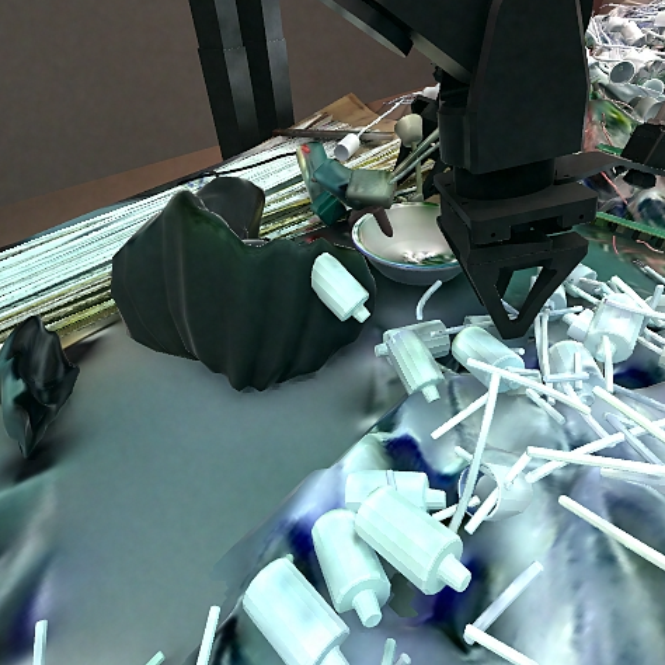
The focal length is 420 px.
By what amount is the black bag near column 159, row 288 deeper than point column 385, row 529, in cm? A rough figure will do. Reply in plain English.
Answer: Approximately 14 centimetres.
How far away does point column 585, row 641 sit from the point where this was shot, in cm? A rough figure will do. Reply in plain English.
Answer: I'd say 16 centimetres.
Work out how far point column 0, row 383 is from the camera's viewpoint. Measure in cm. A rough figure will do. Reply in plain English.
Answer: Point column 0, row 383 sits about 30 centimetres away.
Does the camera see point column 394, row 529 at a greater distance than point column 24, row 327? (yes/no)
Answer: no
Which one is closer up, point column 389, row 274 or point column 202, row 219? Reply in plain English.
Answer: point column 202, row 219
